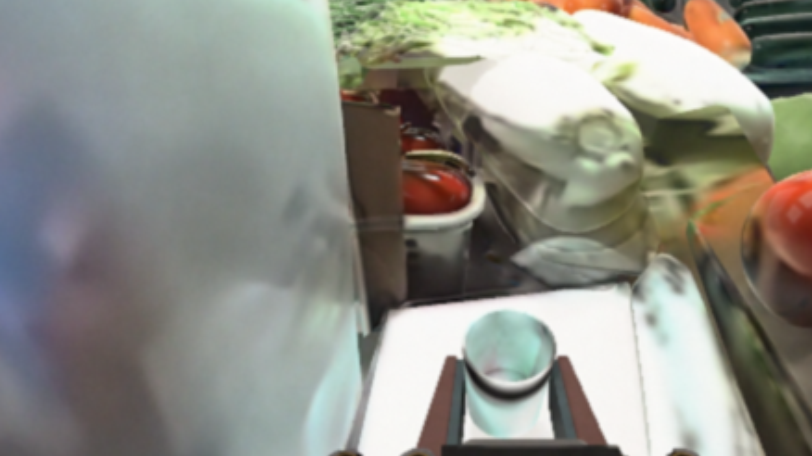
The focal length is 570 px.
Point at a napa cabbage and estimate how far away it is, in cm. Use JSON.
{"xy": [592, 169], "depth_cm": 28.2}
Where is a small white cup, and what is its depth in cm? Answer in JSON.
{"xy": [521, 375], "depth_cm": 22.8}
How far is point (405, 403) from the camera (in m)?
0.236
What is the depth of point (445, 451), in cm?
8.6
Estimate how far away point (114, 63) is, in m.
0.100
